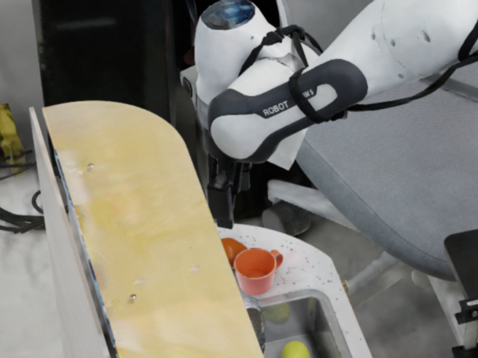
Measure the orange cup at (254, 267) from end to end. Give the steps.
Real span ≈ 6.4 cm
Edge pixels: (244, 291), (263, 248)
Span in pixels = √((263 - 244)² + (291 - 248)²) = 47 px
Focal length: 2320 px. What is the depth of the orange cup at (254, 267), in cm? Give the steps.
Distance = focal length × real span / span in pixels = 2320 × 6.4 / 47 = 315.9 cm
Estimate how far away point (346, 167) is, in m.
3.448
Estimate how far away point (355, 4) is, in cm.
351.7
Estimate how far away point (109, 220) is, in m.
2.676
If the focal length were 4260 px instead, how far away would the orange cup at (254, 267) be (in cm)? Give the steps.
Distance = focal length × real span / span in pixels = 4260 × 6.4 / 47 = 580.1 cm
